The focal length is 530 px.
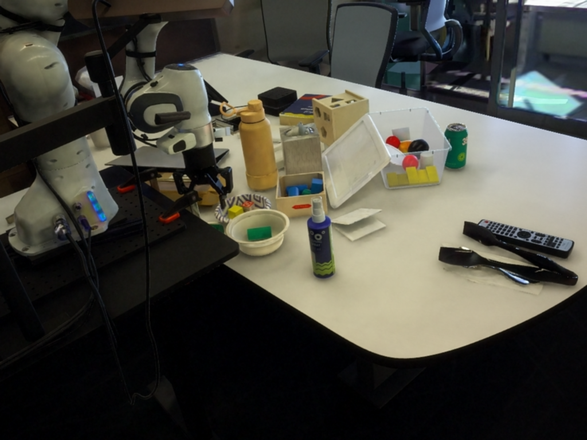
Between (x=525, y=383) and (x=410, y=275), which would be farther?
(x=525, y=383)

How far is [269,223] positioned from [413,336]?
0.496 metres

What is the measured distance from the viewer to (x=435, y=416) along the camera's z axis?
1.701m

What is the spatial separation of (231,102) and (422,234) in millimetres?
1267

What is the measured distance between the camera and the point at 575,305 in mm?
2051

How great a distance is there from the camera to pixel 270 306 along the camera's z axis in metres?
2.249

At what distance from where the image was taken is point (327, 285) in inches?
45.04

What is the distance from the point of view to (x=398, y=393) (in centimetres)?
179.1

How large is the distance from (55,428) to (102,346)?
388 millimetres

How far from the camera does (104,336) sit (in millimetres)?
2205

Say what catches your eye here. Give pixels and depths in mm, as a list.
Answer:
- blue spray bottle (323, 245): 1116 mm
- translucent sheet (491, 277): 1106 mm
- remote control (551, 243): 1143 mm
- white tub lid (361, 154): 1476 mm
- tan water bottle (266, 165): 1506 mm
- chair (352, 58): 2550 mm

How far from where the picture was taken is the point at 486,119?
5.921 feet

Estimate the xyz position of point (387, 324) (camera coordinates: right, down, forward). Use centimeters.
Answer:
(18.3, 20.3, 102.3)

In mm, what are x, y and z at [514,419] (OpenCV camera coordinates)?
(697, 628, 1660)

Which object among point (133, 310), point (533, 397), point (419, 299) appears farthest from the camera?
point (533, 397)

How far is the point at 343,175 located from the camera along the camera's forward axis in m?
1.479

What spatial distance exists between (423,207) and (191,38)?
2.011 metres

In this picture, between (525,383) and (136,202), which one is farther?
(525,383)
